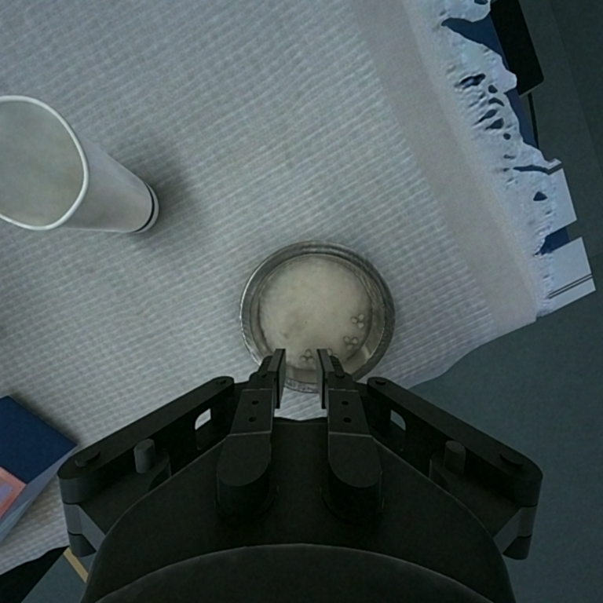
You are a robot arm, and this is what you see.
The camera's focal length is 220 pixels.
Input: How far is the point at <384, 9> displaced sideways from the gripper fingers, in millimeters?
Output: Right 72 mm
Input: The white cup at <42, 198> within 100 mm of the fingers' ends? (Y/N)
Output: N
Input: From the fingertips, how far forward (along the gripper axis) is the point at <43, 483>, in millimeters?
Output: 73 mm
